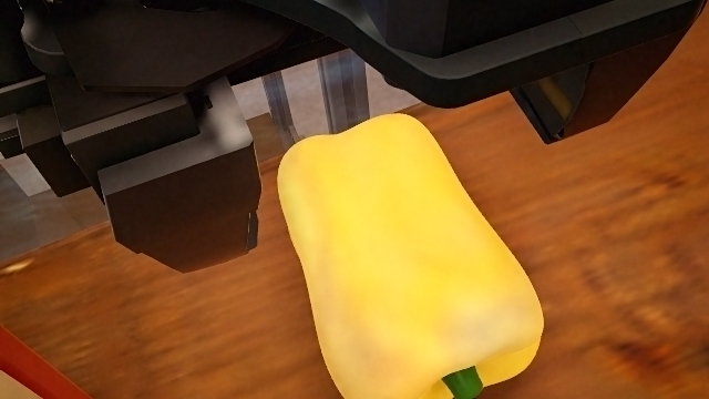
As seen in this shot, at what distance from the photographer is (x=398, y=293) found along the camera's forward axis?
0.457 ft

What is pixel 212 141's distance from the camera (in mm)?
81

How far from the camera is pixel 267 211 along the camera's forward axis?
195 millimetres

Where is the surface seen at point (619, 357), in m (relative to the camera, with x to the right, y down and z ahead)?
(0.058, 0.035, 0.170)

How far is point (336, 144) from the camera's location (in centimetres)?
15.9

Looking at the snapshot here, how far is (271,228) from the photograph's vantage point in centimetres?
19.2

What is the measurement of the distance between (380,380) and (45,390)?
0.063m

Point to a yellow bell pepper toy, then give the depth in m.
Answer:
[422, 292], 0.139 m

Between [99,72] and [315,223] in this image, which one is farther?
[315,223]

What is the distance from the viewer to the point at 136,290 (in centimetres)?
18.6

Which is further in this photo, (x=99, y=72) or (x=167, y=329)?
(x=167, y=329)

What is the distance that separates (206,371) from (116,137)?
108 mm

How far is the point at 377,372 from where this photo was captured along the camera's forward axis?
0.134 metres

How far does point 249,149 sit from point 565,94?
0.056 m

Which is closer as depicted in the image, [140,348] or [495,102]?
[140,348]

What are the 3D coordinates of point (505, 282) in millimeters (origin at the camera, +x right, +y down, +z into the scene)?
(28, 15, 141)

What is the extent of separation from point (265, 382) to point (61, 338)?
5.1 centimetres

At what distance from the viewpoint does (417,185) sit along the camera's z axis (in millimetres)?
152
